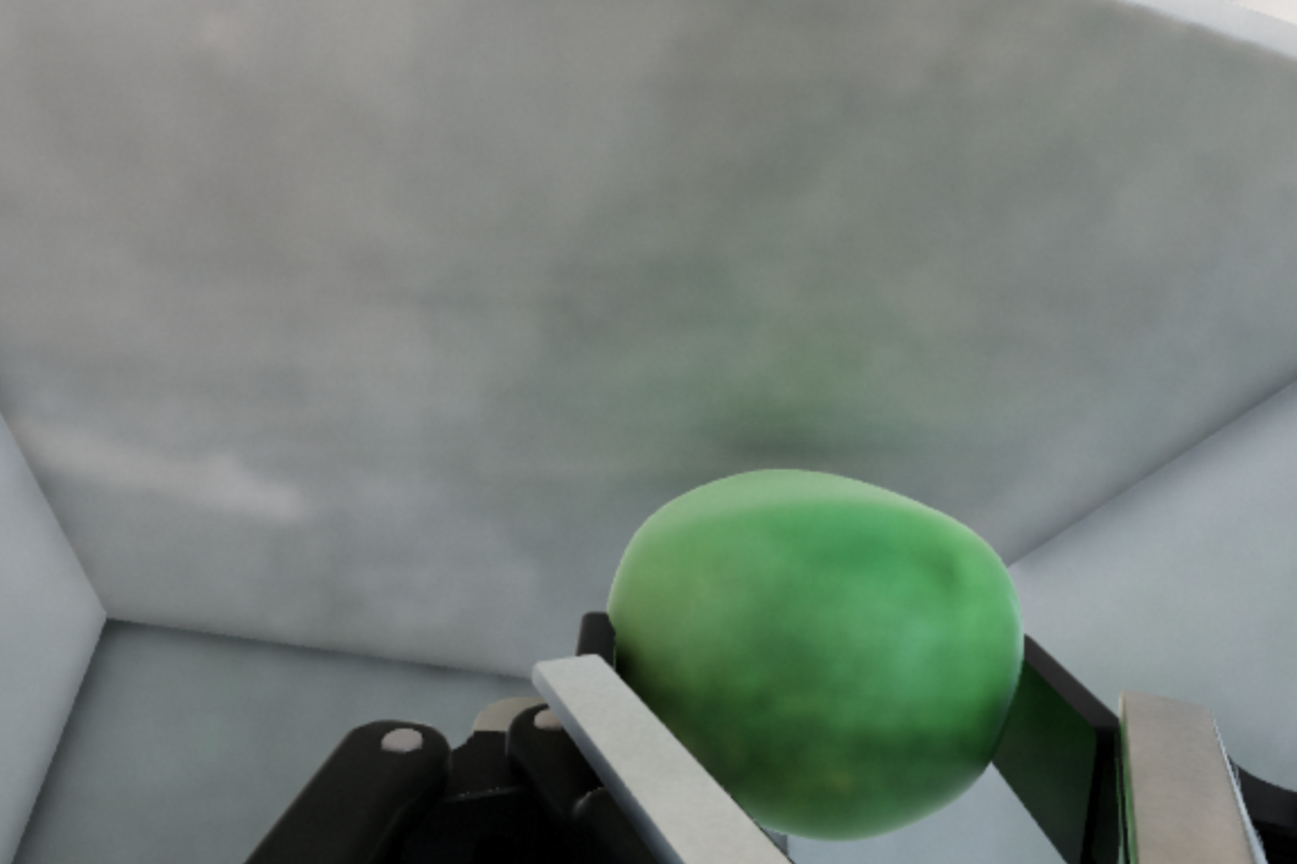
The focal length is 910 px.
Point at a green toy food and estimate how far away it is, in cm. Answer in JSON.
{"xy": [883, 664], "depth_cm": 12.7}
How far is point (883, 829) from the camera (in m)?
0.138
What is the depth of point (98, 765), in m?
0.276
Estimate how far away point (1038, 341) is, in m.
0.158
